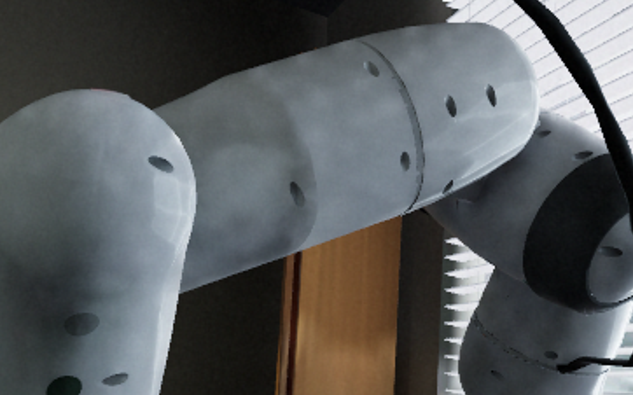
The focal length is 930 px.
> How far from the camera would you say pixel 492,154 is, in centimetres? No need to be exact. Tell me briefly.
57cm.
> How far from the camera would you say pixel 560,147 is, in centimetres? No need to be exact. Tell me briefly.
61cm.
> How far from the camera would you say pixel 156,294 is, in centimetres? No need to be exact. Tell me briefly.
42cm.
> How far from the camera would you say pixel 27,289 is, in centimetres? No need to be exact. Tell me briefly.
39cm.
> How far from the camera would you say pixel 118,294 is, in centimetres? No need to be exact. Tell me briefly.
40cm.
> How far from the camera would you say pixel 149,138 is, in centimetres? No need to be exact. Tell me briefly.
40cm.
